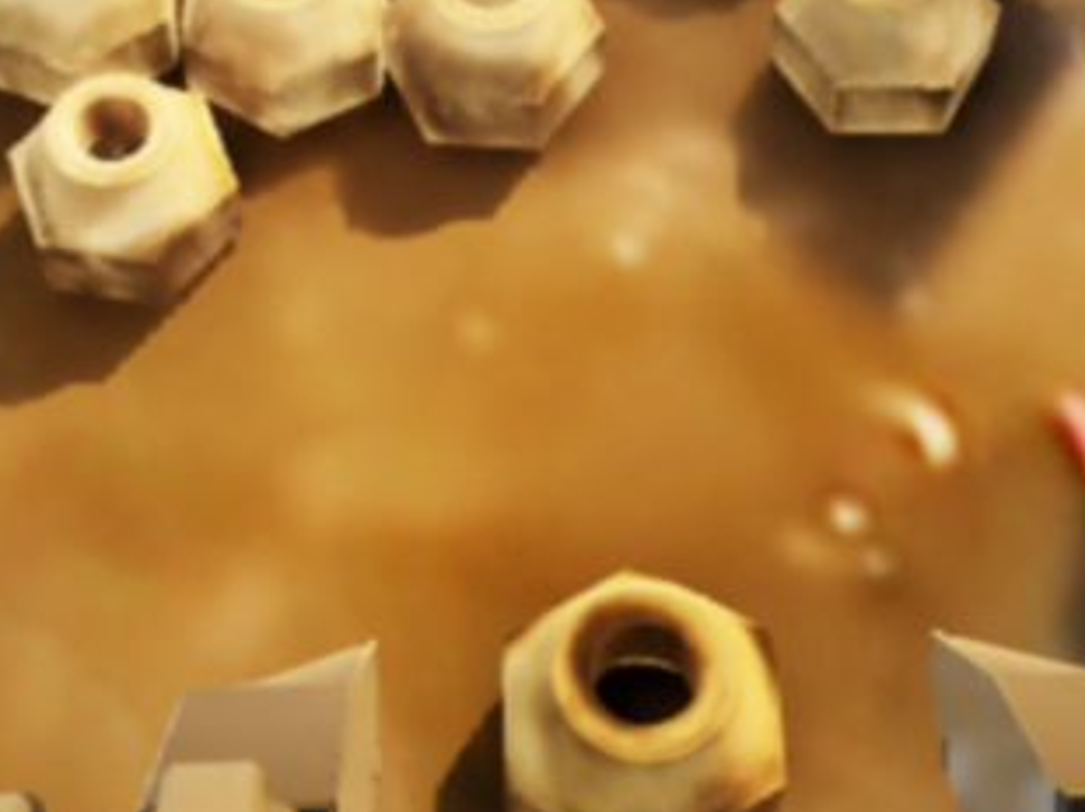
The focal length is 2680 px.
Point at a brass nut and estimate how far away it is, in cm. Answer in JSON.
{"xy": [624, 806], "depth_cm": 22.6}
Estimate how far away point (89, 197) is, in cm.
25.8
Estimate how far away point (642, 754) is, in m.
0.224
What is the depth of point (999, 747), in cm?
19.2
